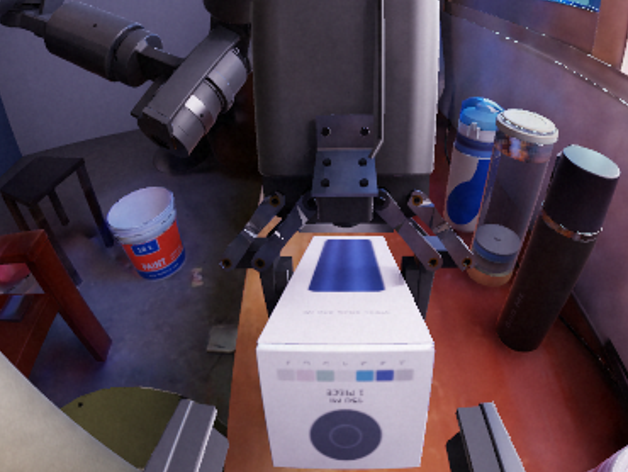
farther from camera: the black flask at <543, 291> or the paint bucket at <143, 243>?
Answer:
paint bucket
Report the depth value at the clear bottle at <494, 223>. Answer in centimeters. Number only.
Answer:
40.5
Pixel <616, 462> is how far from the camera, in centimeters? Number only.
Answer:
15.5
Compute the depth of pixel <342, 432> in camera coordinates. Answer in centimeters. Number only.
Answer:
14.1
